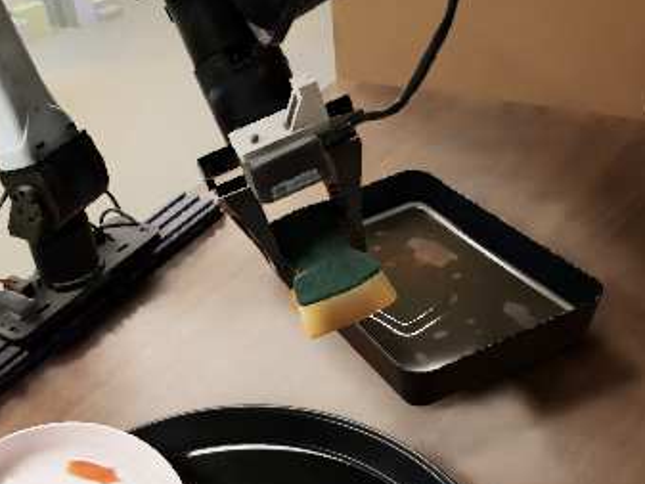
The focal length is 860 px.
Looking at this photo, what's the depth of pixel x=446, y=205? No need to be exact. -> 88 centimeters
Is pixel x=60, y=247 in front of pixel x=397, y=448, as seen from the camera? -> no
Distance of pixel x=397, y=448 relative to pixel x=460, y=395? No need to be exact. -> 10 centimeters
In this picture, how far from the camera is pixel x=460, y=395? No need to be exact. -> 70 centimeters
